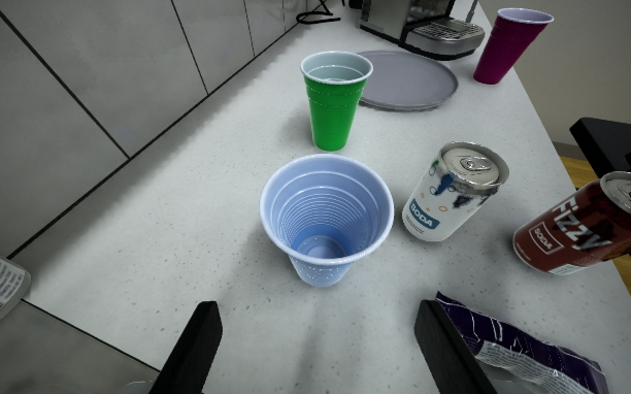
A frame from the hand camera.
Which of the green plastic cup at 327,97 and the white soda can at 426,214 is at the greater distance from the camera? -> The green plastic cup, by depth.
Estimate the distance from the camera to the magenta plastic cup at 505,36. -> It's roughly 41.8 cm from the lens.
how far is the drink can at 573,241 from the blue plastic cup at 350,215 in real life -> Just about 19.3 cm.
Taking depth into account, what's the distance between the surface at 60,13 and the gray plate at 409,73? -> It's about 57.3 cm.
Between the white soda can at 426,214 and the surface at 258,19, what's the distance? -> I'd say 61.2 cm.
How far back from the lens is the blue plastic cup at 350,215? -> 20.7 cm from the camera.
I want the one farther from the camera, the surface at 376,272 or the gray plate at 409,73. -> The gray plate at 409,73.
